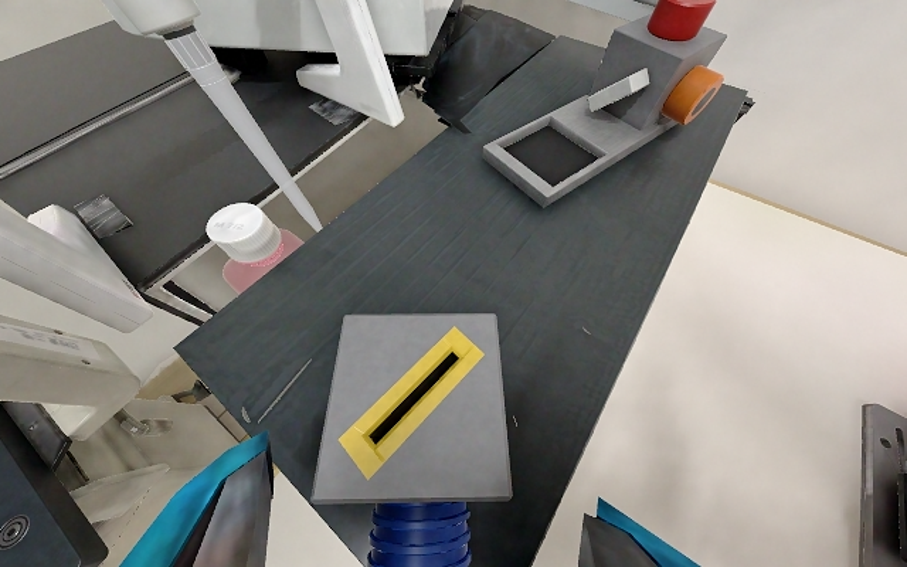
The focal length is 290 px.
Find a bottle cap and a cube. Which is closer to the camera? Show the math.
Bottle cap: pixel (243, 234), depth ~ 20.7 cm
Cube: pixel (432, 414), depth ~ 11.1 cm
Comparison: 11.1 < 20.7
Closer: cube
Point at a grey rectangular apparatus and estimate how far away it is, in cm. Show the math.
Pixel: (645, 90)
Edges: (523, 191), (706, 27)
Span in pixels = sqrt((706 - 523)**2 + (191 - 27)**2) = 246 px
Actual span ~ 22.0 cm
Distance = focal length * actual span / span in pixels = 290 * 22.0 / 246 = 25.9 cm
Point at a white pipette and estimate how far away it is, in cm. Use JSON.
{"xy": [197, 60], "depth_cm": 16.0}
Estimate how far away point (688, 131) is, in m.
0.310
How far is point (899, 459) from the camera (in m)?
0.294
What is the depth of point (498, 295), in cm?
21.4
